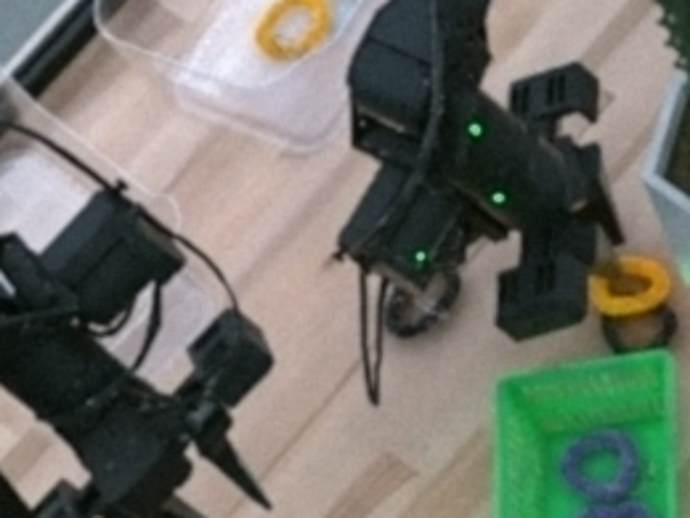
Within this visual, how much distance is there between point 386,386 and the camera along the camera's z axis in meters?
3.280

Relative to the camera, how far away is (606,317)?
3.237 m

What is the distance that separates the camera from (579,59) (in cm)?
336.7

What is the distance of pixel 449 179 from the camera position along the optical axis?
3.080 m

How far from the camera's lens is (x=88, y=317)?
2.914m

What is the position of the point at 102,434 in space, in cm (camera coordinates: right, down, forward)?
(-14.2, 10.2, 293.0)

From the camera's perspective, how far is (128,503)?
2.904 m

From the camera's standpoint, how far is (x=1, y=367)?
2922mm

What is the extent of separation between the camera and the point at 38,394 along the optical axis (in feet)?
9.608

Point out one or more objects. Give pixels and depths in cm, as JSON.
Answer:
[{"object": "purple spring keychain", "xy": [585, 442], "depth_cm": 319.1}, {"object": "yellow spring keychain", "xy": [643, 266], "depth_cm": 324.9}]
